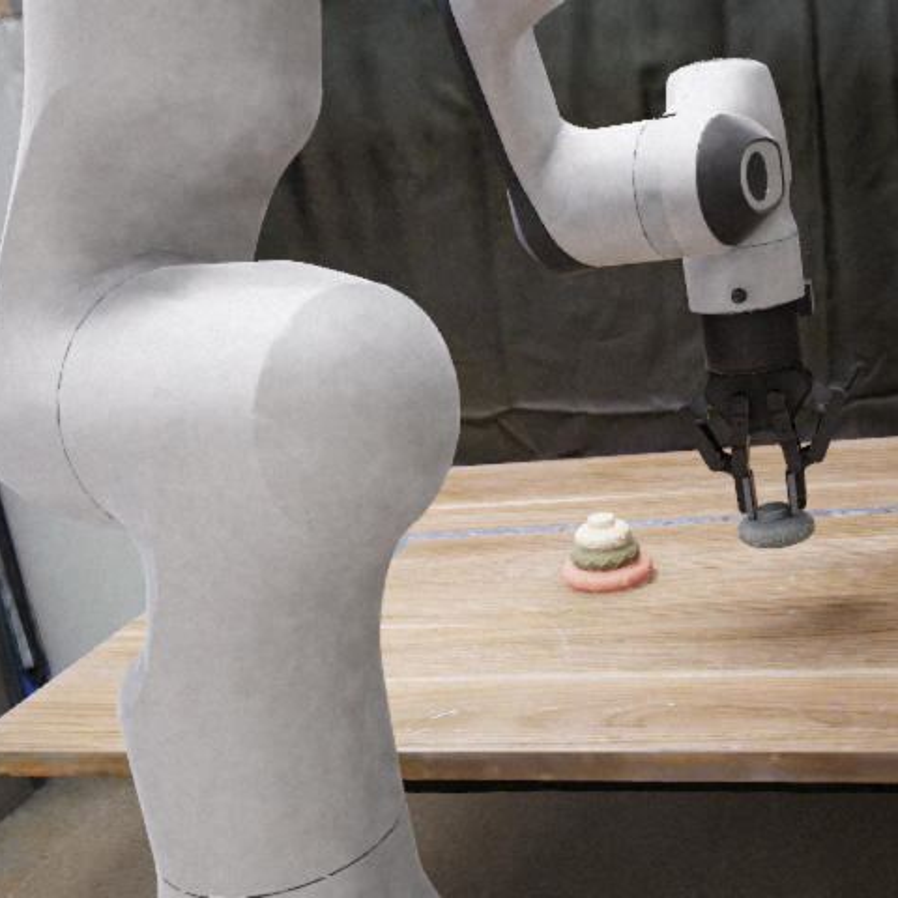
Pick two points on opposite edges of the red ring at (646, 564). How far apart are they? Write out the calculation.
Physical span ≈ 8.3 cm
Opposite edges: (565, 580), (652, 567)
Span in pixels = √((652 - 565)² + (580 - 567)²) = 88 px
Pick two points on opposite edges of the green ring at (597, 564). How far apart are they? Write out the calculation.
Physical span ≈ 6.5 cm
Opposite edges: (570, 560), (639, 551)
Span in pixels = √((639 - 570)² + (560 - 551)²) = 70 px
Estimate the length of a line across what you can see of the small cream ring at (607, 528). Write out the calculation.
Physical span ≈ 5.2 cm
Opposite edges: (576, 532), (631, 532)
Span in pixels = 631 - 576 = 55 px
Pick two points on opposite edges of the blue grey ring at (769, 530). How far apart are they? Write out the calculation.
Physical span ≈ 5.9 cm
Opposite edges: (739, 524), (815, 524)
Span in pixels = 815 - 739 = 76 px
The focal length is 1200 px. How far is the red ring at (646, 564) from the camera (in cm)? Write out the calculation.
Depth = focal length × physical span / span in pixels = 1200 × 8.3 / 88 = 113.2 cm
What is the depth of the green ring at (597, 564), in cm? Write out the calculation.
Depth = focal length × physical span / span in pixels = 1200 × 6.5 / 70 = 111.4 cm
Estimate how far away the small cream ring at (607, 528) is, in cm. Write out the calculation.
Depth = focal length × physical span / span in pixels = 1200 × 5.2 / 55 = 113.5 cm
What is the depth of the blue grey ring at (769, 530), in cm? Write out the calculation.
Depth = focal length × physical span / span in pixels = 1200 × 5.9 / 76 = 93.2 cm
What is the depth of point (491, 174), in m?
1.459
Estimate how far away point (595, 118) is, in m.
1.411
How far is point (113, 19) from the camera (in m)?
0.417
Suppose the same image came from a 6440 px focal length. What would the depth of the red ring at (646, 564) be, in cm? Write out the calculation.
Depth = focal length × physical span / span in pixels = 6440 × 8.3 / 88 = 607.4 cm
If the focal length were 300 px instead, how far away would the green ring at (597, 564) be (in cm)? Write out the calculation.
Depth = focal length × physical span / span in pixels = 300 × 6.5 / 70 = 27.9 cm
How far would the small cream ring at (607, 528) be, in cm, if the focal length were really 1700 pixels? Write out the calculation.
Depth = focal length × physical span / span in pixels = 1700 × 5.2 / 55 = 160.7 cm
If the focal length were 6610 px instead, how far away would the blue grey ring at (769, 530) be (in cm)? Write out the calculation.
Depth = focal length × physical span / span in pixels = 6610 × 5.9 / 76 = 513.1 cm
